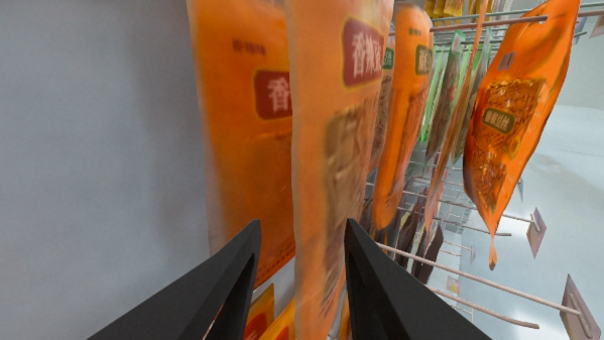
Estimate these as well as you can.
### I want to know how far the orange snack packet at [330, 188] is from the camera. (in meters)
Roughly 0.123 metres

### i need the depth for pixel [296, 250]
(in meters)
Roughly 0.116 metres

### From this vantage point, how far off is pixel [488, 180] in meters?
Roughly 0.272 metres

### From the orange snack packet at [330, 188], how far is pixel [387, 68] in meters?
Roughly 0.286 metres

